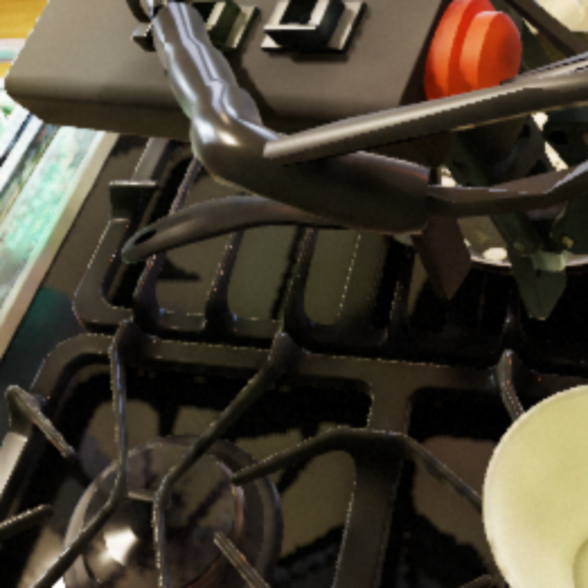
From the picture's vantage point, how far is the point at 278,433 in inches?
22.70

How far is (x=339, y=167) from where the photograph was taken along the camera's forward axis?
5.49 inches

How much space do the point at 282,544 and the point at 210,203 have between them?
0.633ft

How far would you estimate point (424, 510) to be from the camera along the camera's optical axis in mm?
528

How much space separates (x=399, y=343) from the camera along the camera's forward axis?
557 millimetres

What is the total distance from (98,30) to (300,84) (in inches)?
3.07

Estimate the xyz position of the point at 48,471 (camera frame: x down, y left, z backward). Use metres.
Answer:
(0.108, 0.152, -0.594)

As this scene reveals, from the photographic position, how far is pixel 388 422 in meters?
0.533

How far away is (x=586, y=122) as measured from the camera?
26.8 cm

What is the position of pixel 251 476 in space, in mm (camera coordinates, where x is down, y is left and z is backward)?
(93, 23, -502)

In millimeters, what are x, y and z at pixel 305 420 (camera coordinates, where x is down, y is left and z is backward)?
(74, -6, -578)

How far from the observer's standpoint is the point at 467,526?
0.518m

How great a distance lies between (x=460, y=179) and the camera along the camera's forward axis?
0.309m

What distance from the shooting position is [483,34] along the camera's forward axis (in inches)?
6.86

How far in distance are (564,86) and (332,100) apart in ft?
0.245
